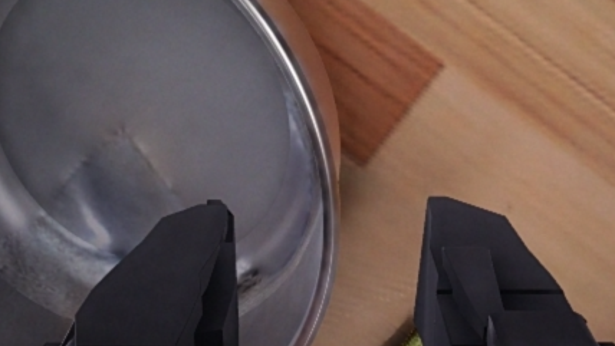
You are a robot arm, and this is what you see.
Looking at the image, how far left or right of the fingertips is the surface at (571, 282)? Tell me briefly. Answer: 2.1 inches to the right.
Compute the up-down displacement of the surface at (571, 282) from the gripper's pointing axis in the end effector's frame. Tell me briefly. Answer: The surface at (571, 282) is 1.0 inches down.
Along the line the hand is pointing, how far ahead of the fingertips does the surface at (571, 282) lie? Tell me briefly. Answer: That'd be 1.7 inches.
